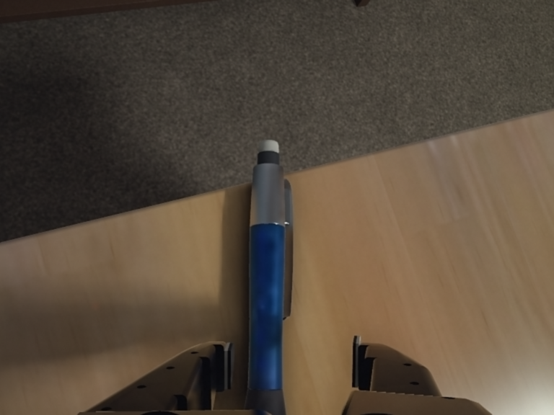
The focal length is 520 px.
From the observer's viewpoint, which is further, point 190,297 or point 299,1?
point 299,1

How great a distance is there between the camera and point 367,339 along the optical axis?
0.17m

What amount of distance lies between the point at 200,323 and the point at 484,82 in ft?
3.88

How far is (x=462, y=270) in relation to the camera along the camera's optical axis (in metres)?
0.18

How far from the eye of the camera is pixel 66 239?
146mm

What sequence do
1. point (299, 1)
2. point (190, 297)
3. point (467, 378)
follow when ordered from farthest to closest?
point (299, 1)
point (467, 378)
point (190, 297)

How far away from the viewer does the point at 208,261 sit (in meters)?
0.16

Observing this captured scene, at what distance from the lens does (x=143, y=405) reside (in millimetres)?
88

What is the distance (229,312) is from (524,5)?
1.38 meters

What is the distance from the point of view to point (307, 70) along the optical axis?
1052mm

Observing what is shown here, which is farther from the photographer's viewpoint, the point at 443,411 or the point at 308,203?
the point at 308,203

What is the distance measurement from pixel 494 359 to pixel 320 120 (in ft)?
2.91

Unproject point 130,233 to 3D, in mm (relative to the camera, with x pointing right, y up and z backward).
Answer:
(-42, -8, -151)

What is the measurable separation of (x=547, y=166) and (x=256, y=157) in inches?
31.06

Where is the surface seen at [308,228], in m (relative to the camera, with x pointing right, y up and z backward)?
(0.010, -0.007, -0.168)

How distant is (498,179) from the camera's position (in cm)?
19.5

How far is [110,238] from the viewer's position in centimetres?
14.9
